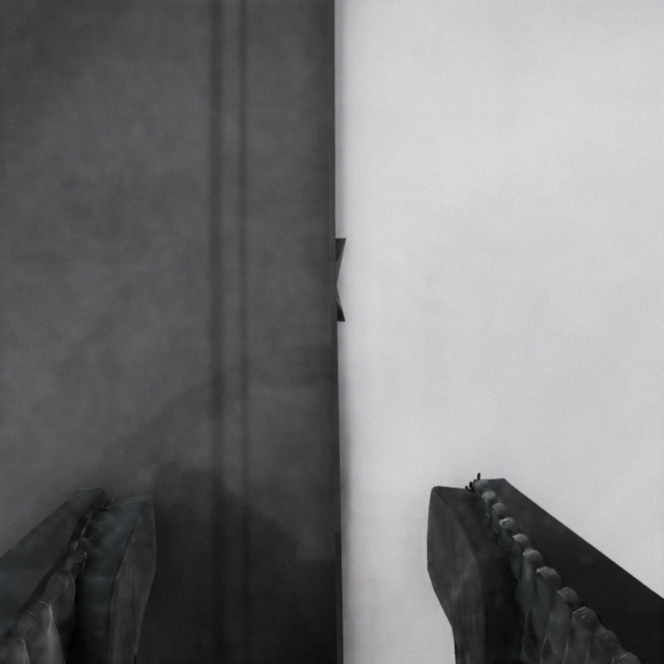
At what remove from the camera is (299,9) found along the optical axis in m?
0.12

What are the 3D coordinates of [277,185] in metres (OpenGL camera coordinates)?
(-0.009, 0.023, -0.122)

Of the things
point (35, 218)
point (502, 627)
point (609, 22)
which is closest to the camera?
point (502, 627)

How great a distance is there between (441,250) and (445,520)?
0.05 m

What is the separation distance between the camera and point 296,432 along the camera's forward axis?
0.393 ft

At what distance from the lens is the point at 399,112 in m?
0.13

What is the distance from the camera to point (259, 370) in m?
0.12

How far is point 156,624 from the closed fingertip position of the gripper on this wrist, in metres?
0.03

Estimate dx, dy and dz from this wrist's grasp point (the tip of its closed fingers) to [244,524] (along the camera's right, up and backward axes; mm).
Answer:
(-8, -4, -19)

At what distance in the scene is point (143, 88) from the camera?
0.12 metres

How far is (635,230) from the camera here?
136mm

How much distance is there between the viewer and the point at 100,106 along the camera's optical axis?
12.0 centimetres

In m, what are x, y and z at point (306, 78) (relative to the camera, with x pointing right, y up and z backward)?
(-0.004, 0.041, -0.123)

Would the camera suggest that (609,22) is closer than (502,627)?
No

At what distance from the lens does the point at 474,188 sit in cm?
13.4

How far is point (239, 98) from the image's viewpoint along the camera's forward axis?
0.12 m

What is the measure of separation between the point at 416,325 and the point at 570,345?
27mm

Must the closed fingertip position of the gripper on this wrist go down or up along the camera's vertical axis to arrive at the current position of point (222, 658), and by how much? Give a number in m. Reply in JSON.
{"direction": "down", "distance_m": 0.024}

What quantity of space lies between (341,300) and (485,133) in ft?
0.13

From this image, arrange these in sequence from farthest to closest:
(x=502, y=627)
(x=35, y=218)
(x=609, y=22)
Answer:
(x=609, y=22)
(x=35, y=218)
(x=502, y=627)

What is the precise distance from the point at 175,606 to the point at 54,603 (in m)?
0.05

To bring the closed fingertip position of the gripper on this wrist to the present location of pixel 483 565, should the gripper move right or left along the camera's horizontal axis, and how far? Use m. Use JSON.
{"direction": "right", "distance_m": 0.021}

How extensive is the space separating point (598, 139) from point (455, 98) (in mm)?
27

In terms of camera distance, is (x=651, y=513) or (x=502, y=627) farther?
(x=651, y=513)

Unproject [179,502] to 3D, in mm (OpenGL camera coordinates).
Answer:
(-23, -26, -117)

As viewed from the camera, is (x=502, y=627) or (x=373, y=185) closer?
(x=502, y=627)

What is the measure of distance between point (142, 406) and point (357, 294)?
0.04 meters
